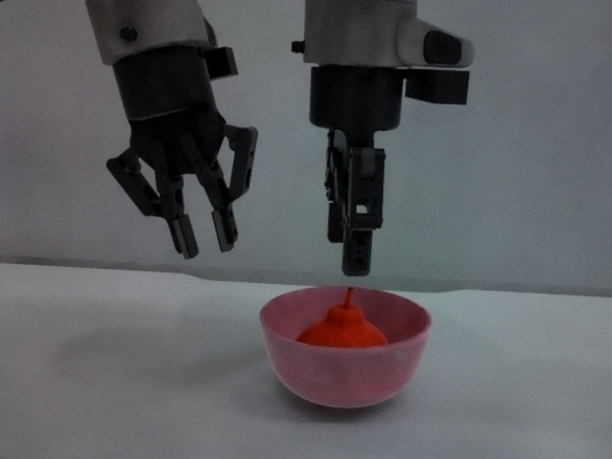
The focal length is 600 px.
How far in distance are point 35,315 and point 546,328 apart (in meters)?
0.60

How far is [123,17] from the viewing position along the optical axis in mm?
454

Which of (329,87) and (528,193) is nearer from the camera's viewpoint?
(329,87)

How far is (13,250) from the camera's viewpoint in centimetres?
90.6

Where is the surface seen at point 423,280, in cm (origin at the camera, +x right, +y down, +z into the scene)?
(16.2, 7.1, 82.5)

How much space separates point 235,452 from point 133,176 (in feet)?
0.81

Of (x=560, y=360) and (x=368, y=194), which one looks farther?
(x=560, y=360)

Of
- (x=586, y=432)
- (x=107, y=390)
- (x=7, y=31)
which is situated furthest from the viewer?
(x=7, y=31)

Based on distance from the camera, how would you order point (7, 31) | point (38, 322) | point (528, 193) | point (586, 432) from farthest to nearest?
point (7, 31), point (528, 193), point (38, 322), point (586, 432)

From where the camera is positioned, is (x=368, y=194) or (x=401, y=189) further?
(x=401, y=189)

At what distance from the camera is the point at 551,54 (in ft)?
2.41

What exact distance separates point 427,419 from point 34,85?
690 millimetres

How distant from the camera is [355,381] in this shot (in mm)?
461

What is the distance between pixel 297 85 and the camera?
78.8cm

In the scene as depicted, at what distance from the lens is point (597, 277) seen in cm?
78.9

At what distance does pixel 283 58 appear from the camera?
2.568ft

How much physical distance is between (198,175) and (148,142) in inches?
2.03

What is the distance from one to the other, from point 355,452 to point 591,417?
0.687 ft

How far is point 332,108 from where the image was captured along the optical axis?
1.510 ft

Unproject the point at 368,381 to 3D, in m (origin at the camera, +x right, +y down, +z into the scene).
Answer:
(0.049, 0.117, 0.463)

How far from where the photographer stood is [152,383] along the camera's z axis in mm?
549

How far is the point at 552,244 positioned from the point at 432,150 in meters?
0.20

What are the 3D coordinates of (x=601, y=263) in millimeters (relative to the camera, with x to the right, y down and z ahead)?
(390, 45, 784)
